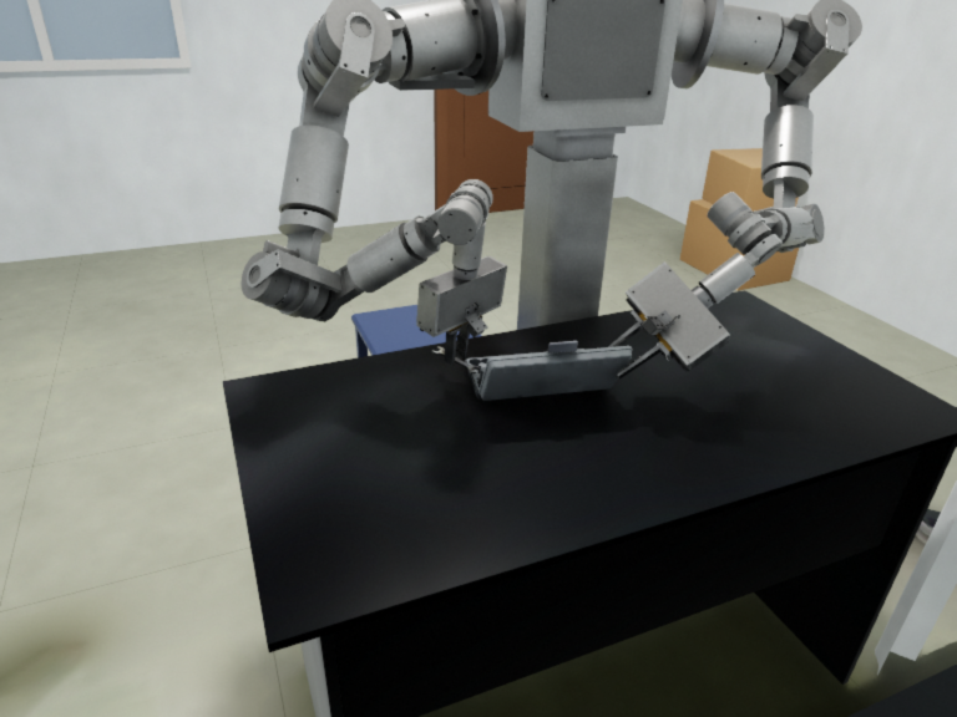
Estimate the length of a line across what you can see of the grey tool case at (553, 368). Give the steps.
True size ~ 28.8 cm
Edges: (469, 376), (629, 361)
Apparent size = sqrt((629 - 469)**2 + (376 - 361)**2) = 161 px
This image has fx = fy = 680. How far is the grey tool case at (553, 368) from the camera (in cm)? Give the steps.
Depth = focal length * true size / apparent size = 680 * 28.8 / 161 = 121.6 cm
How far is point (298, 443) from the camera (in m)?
1.08
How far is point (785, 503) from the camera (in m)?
1.16
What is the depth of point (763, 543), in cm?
119.0
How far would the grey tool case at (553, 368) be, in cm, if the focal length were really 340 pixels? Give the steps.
Depth = focal length * true size / apparent size = 340 * 28.8 / 161 = 60.8 cm
